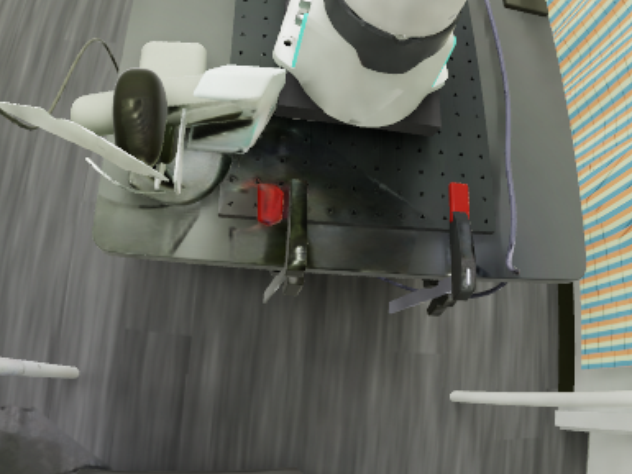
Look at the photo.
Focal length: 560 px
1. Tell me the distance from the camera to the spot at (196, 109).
18.3 in
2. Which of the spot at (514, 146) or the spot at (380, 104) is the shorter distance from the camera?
the spot at (380, 104)
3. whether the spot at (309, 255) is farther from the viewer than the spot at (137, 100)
yes
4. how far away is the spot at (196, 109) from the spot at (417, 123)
9.0 in
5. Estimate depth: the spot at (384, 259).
22.9 in
